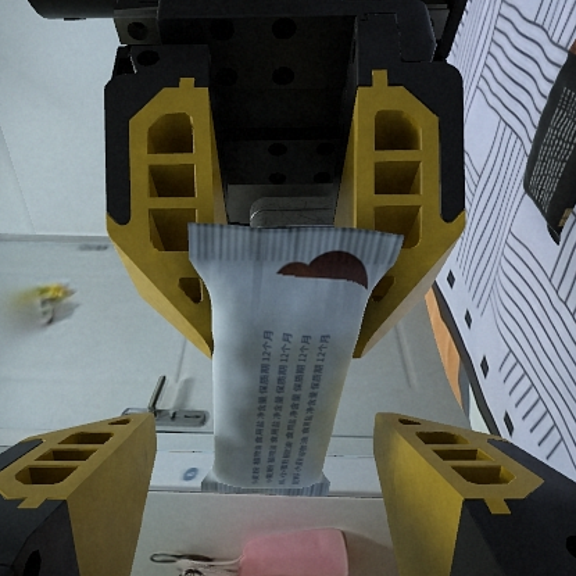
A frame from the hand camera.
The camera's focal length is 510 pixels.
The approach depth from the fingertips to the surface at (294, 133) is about 2 inches.
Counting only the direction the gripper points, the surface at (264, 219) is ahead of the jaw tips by 3 inches.
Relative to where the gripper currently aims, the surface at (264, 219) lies 0 inches left and 2 inches up.
